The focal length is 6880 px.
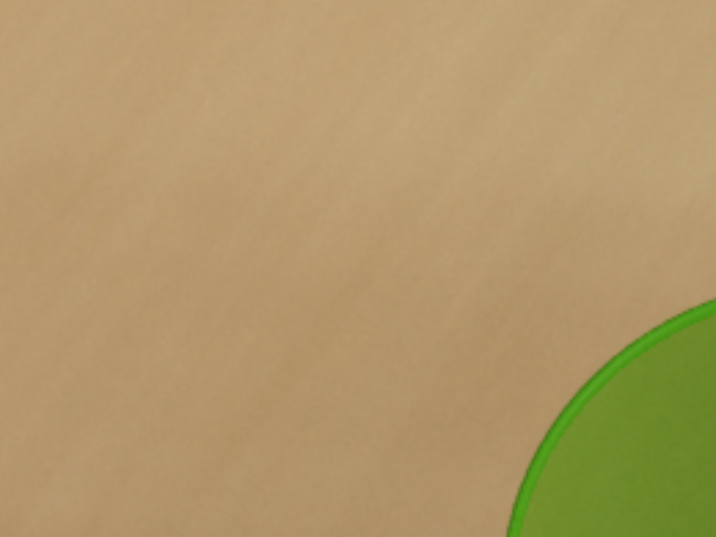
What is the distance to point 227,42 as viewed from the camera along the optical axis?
2.675 ft

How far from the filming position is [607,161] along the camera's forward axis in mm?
811

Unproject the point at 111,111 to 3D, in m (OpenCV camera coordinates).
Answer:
(-0.029, -0.018, 0.810)

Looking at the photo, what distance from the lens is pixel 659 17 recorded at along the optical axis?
821mm

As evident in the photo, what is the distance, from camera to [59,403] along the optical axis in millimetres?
791

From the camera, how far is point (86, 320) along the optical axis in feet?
2.612

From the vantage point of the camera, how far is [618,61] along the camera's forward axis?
0.818 m

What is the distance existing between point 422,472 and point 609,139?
5.0 cm

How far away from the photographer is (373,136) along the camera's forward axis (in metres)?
0.811

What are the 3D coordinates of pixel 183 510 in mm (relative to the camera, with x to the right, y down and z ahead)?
(-20, 28, 785)

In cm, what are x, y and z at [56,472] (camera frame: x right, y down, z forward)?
(-3.4, 2.3, 78.7)

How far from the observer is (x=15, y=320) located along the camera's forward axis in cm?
79.5

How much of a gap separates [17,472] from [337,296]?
1.73 inches

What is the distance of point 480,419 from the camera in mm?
794
